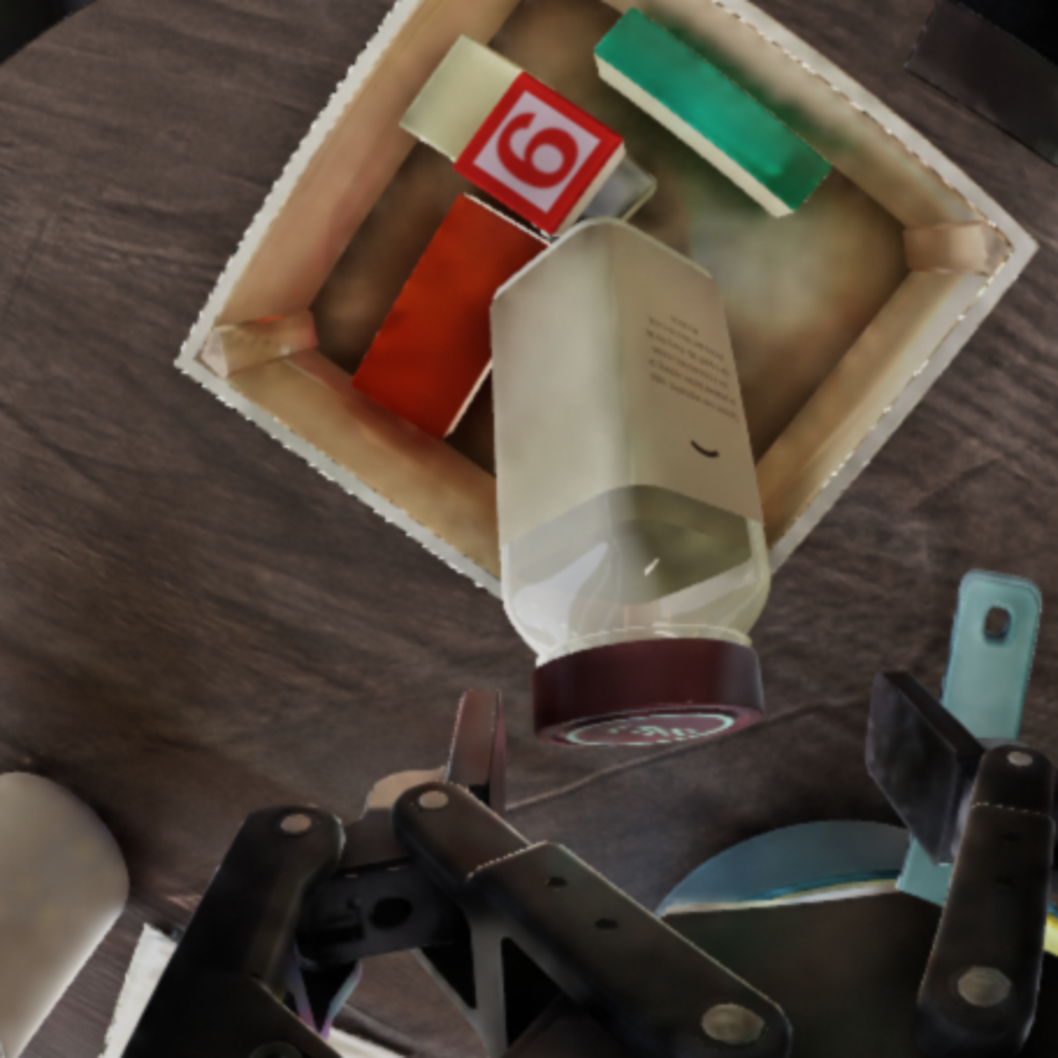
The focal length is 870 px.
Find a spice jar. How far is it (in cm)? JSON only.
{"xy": [639, 506], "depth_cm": 14.9}
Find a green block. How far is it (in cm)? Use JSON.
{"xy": [780, 170], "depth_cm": 17.5}
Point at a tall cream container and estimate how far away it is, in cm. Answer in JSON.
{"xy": [19, 882], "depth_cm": 25.4}
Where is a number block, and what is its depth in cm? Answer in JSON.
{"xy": [555, 170], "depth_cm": 16.1}
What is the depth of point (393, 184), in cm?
21.3
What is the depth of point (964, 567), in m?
0.23
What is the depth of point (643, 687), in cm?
14.3
